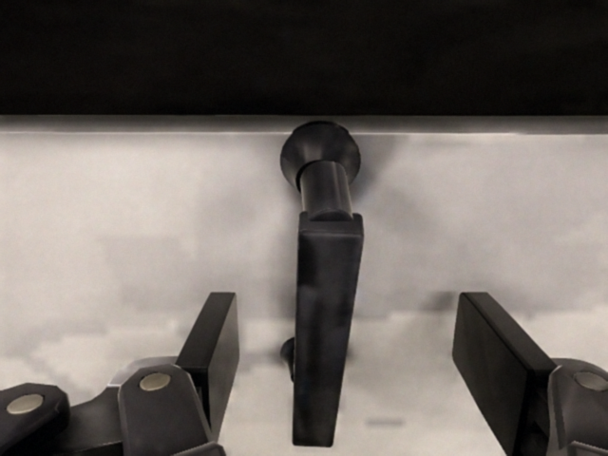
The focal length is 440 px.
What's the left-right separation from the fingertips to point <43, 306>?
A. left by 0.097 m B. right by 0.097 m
A
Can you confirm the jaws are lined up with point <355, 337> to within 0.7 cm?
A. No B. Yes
A
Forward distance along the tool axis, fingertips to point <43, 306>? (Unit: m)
0.016 m
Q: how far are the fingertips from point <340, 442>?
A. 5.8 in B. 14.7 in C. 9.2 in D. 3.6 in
D
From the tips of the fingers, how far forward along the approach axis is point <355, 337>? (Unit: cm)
1.7 cm
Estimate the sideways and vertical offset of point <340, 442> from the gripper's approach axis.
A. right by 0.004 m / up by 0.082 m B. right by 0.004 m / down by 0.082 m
B
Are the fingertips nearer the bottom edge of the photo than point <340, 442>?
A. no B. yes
A
